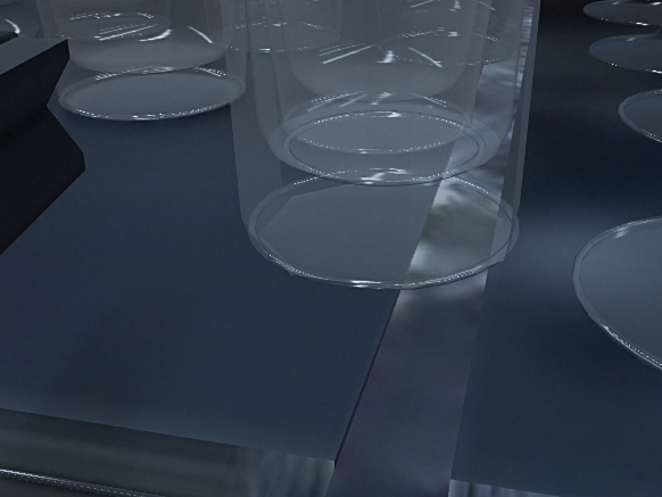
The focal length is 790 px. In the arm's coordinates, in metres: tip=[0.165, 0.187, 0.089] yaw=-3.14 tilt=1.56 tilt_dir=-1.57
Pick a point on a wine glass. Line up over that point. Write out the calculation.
Wine glass: pixel (655, 54)
Going straight down, the gripper lands at: (390, 215)
Offset right in the image ≈ 0.103 m
Offset up in the image ≈ 0.177 m
Image right, in the arm's axes = (cos(yaw), sin(yaw)) = (cos(-3.14), sin(-3.14)) = (-1.000, -0.002)
Image up, in the arm's axes = (-sin(yaw), cos(yaw)) = (0.002, -1.000)
Move = offset right * image right + offset up * image up = 0.103 * (-1.000, -0.002) + 0.177 * (0.002, -1.000) = (-0.103, -0.177) m
Goal = tip + move = (0.165, 0.187) + (-0.103, -0.177) = (0.062, 0.010) m
Length of the move = sqrt((-0.103)^2 + (-0.177)^2) = 0.205 m
Lined up to begin with (within 0.02 m)? 0.205 >= 0.02, so no
